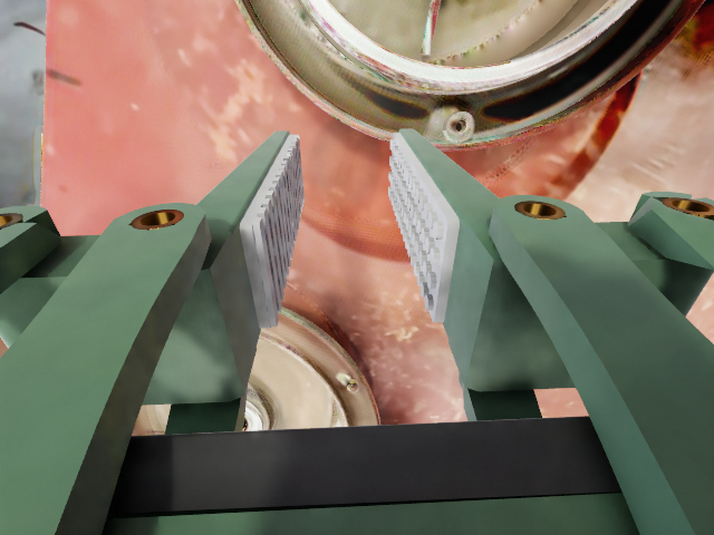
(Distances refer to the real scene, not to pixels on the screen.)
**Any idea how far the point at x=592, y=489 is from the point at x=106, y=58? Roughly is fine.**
Around 0.24 metres.

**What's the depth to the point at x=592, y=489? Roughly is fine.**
0.02 metres from the camera.

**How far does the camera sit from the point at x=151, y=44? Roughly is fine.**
0.17 metres, roughly.

